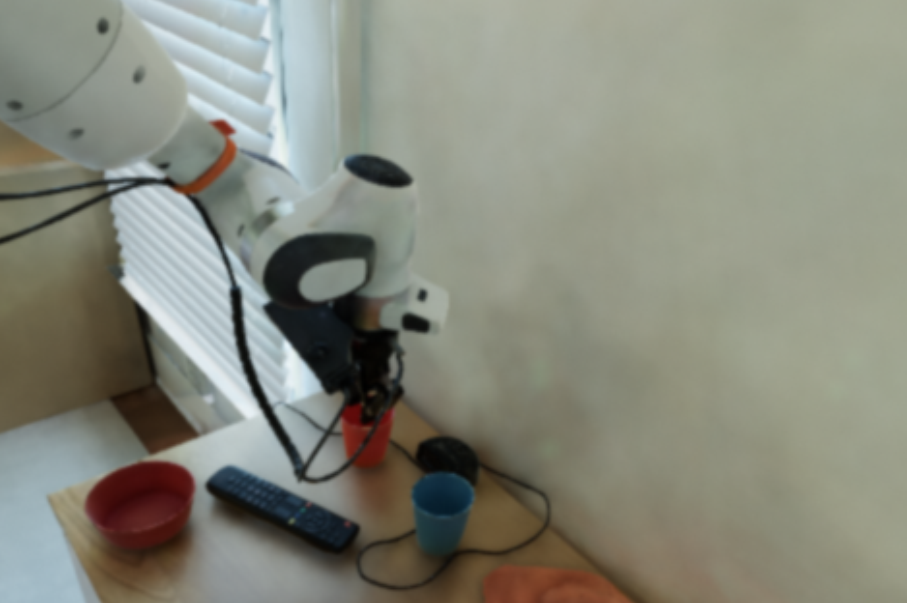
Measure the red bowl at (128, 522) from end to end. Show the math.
True size ≈ 12.6 cm
Opposite edges: (85, 504), (192, 504)
Size in the image = 192 − 85 = 107 px
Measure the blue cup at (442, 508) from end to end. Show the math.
True size ≈ 10.2 cm
Opposite edges: (442, 473), (442, 556)
Size in the image = 556 − 473 = 83 px
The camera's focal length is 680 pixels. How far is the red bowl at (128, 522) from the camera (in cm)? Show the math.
Distance from the camera = focal length × true size ÷ size in the image = 680 × 12.6 ÷ 107 = 80.1 cm
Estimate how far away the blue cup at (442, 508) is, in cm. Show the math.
Distance from the camera = focal length × true size ÷ size in the image = 680 × 10.2 ÷ 83 = 83.6 cm
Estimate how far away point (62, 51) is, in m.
0.40
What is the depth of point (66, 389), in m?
2.04
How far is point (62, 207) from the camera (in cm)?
182.2
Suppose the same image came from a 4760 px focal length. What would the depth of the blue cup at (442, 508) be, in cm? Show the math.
Distance from the camera = focal length × true size ÷ size in the image = 4760 × 10.2 ÷ 83 = 585.0 cm
